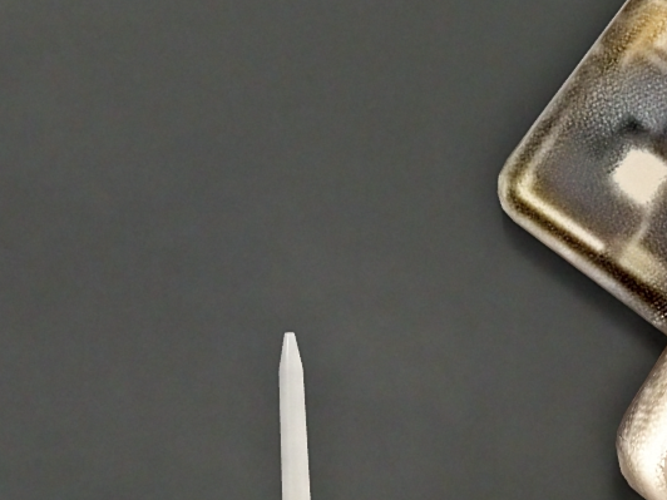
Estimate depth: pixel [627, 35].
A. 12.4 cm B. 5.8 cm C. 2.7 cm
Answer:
A
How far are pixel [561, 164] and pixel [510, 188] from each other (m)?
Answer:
0.006 m
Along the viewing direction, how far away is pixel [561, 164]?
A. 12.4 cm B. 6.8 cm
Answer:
A
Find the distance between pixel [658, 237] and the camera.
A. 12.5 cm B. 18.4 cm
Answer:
A
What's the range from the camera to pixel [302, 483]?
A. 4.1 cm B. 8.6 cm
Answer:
B
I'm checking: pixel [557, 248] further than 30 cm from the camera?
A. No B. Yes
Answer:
A
